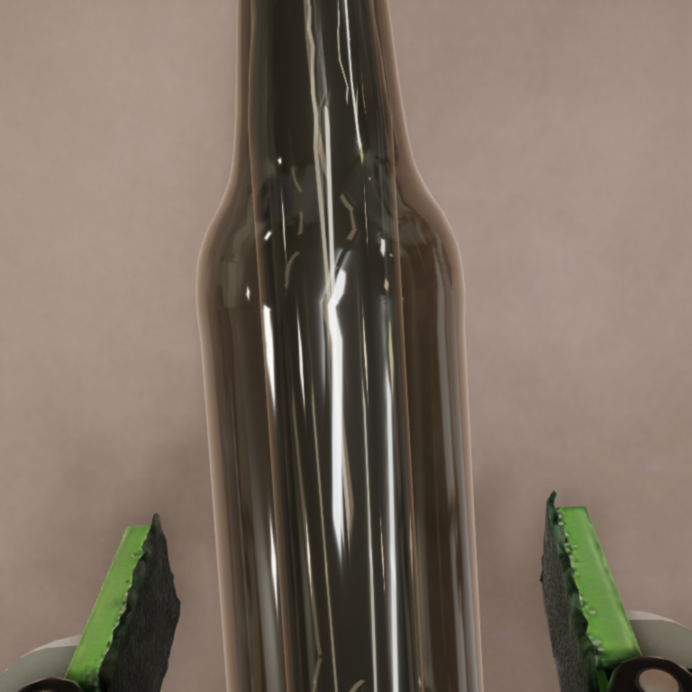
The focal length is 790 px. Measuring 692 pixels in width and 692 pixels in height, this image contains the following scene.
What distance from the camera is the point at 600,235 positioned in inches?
7.02

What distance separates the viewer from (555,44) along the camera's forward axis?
176 mm

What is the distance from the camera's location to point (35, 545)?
19.0cm

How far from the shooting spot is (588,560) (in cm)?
12.6

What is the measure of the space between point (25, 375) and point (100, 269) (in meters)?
0.031

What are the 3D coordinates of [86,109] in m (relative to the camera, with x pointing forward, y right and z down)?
(0.181, -0.060, -0.055)

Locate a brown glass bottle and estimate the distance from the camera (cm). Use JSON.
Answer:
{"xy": [330, 276], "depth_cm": 12.9}

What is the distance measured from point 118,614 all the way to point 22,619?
0.278 feet

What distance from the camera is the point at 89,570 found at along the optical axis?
190mm

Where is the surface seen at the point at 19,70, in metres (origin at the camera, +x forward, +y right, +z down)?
(0.181, -0.075, -0.063)

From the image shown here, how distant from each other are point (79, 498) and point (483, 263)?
11.1cm

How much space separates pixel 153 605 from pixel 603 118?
0.453ft

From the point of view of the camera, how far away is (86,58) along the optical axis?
0.592 ft

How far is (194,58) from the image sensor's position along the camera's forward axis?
17.9 centimetres

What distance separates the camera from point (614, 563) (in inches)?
7.24
